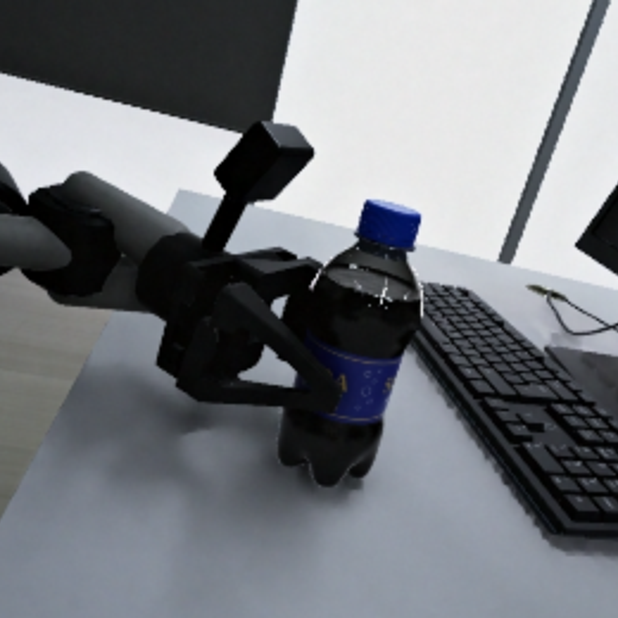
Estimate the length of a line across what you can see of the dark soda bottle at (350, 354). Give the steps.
Physical size ≈ 13.4 cm
Edges: (315, 481), (382, 242)
Size in pixels = sqrt((382 - 315)^2 + (481 - 242)^2) = 248 px
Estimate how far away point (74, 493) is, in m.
0.303
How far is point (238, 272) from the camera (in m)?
0.357
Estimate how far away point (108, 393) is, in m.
0.393
